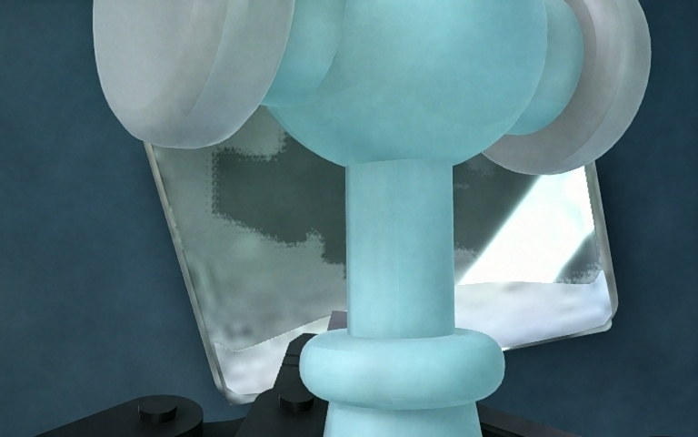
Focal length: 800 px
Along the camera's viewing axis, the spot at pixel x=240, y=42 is 7.4cm out.
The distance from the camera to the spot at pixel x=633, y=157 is 20.5cm.
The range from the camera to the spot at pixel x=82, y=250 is 21.6cm.
